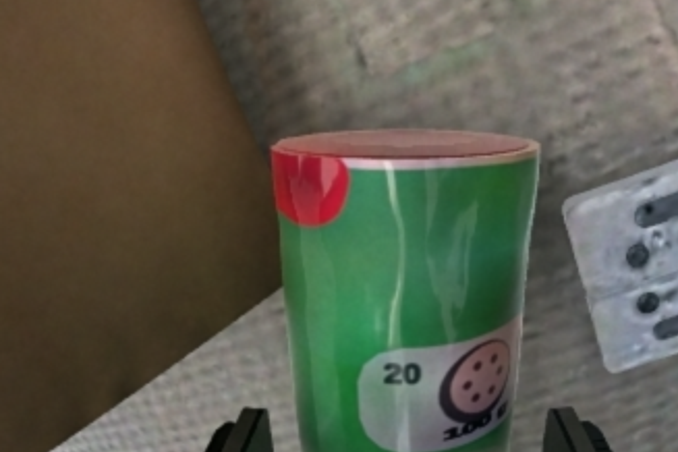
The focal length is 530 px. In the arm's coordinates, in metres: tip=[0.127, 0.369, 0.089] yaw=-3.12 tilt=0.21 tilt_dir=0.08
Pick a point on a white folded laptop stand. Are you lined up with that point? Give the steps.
White folded laptop stand: at (662, 274)
Where the gripper would land: (427, 369)
Error right in the image ≈ 0.078 m
Error up in the image ≈ 0.047 m
Image right, in the arm's axes = (cos(yaw), sin(yaw)) = (cos(-3.12), sin(-3.12)) = (-1.000, -0.022)
Image up, in the arm's axes = (-sin(yaw), cos(yaw)) = (0.022, -1.000)
Move = error right × image right + error up × image up = 0.078 × (-1.000, -0.022) + 0.047 × (0.022, -1.000) = (-0.077, -0.049) m
Target = tip + move = (0.127, 0.369) + (-0.077, -0.049) = (0.050, 0.320) m
Distance to move = √((-0.077)² + (-0.049)²) = 0.091 m
Lined up (within 0.02 m)? 0.091 ≥ 0.02, so no
